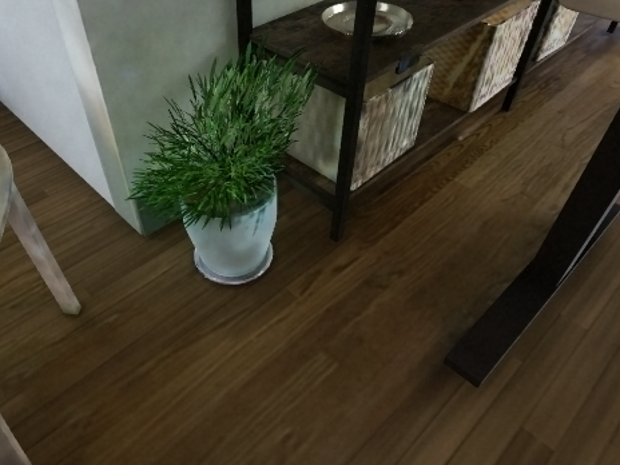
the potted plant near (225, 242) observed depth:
96.6 centimeters
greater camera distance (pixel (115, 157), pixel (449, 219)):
pixel (449, 219)
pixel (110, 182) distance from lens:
114.0 centimeters
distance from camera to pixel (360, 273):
113.6 centimeters
